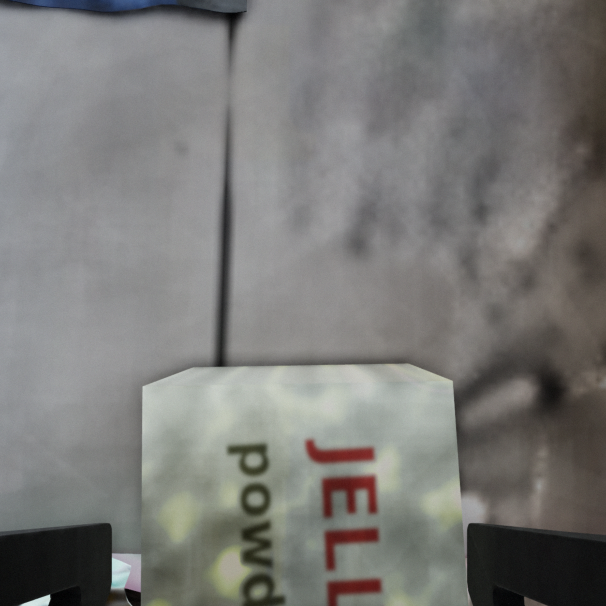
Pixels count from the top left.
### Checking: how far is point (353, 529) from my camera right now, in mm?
94

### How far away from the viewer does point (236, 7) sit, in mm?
133

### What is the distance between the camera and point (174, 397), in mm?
95

